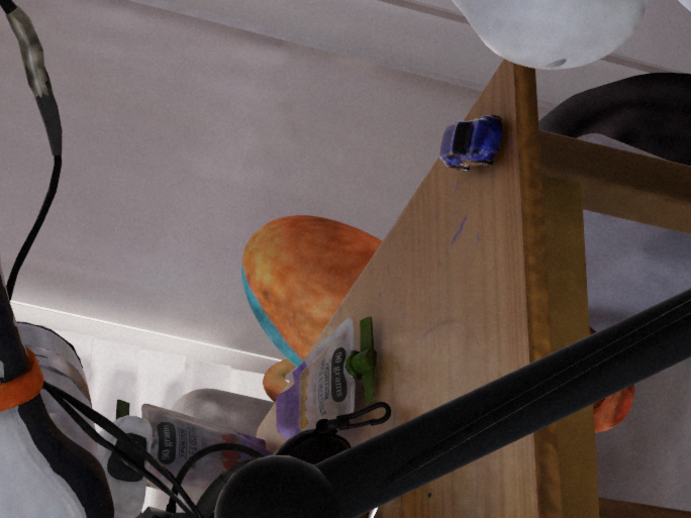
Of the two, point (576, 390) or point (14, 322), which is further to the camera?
point (14, 322)

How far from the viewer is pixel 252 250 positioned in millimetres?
2977

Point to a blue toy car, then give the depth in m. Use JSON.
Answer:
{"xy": [471, 144], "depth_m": 1.995}

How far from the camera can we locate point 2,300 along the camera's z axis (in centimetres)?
160.1

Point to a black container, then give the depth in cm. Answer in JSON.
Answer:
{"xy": [325, 441], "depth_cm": 209.2}

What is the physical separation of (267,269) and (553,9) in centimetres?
142.9

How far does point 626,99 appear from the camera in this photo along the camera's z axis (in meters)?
3.085

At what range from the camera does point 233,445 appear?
1.778 m

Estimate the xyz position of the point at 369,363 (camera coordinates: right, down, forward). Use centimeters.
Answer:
(1.7, 7.4, 213.2)

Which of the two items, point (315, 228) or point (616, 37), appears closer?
point (616, 37)

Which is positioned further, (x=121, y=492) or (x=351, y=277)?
(x=351, y=277)

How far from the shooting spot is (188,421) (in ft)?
7.629

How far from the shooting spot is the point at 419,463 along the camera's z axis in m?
1.132

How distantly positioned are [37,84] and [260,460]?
1.883ft

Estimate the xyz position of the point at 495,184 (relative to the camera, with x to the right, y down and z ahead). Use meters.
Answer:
(0.100, -0.050, 1.987)

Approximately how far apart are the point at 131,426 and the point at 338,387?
1.200ft

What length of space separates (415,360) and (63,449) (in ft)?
1.541

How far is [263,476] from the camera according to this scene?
1.109 meters

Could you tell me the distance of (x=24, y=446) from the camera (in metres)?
1.630
